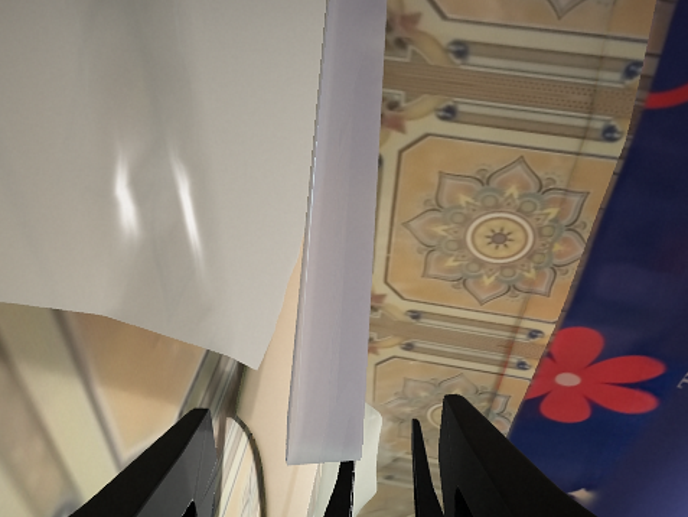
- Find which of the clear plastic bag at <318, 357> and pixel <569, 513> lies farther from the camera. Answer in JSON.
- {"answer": "clear plastic bag at <318, 357>"}
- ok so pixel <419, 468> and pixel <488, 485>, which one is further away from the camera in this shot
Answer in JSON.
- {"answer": "pixel <419, 468>"}
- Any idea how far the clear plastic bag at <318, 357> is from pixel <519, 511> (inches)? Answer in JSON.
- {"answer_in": 1.6}
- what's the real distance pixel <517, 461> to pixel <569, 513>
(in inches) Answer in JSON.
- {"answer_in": 0.5}
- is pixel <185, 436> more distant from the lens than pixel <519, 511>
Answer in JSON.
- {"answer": true}
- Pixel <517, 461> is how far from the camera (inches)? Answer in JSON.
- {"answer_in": 2.9}
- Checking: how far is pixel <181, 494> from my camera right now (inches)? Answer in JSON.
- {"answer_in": 3.3}
